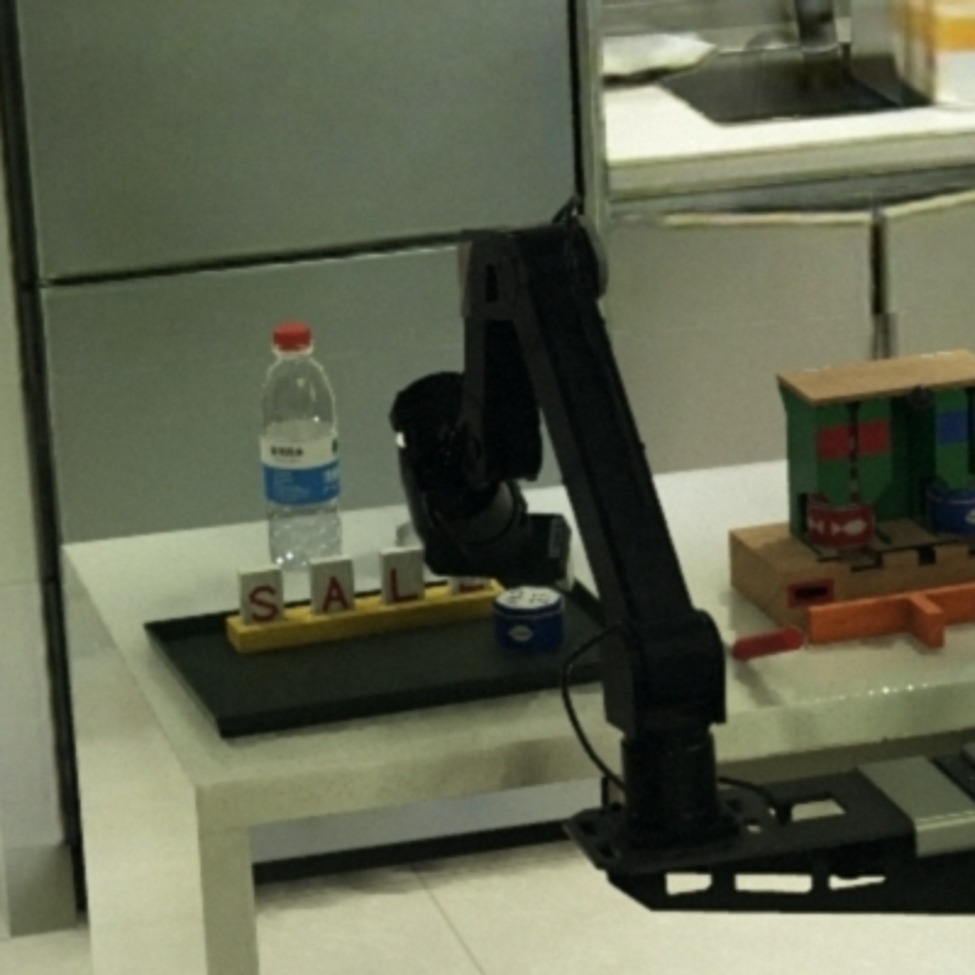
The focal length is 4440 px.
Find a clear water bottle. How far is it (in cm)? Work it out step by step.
Position in the image: (304, 409)
Edge pixels: (261, 461), (339, 456)
Size in pixels = √((339 - 261)² + (461 - 456)²) = 78 px
Physical size ≈ 6.4 cm
Distance from the camera = focal length × physical size / size in pixels = 4440 × 6.4 / 78 = 364.3 cm
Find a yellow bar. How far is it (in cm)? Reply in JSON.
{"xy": [365, 624], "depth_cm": 358.8}
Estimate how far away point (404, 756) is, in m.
3.348
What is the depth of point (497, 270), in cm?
316.4
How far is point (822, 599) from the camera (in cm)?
360.3
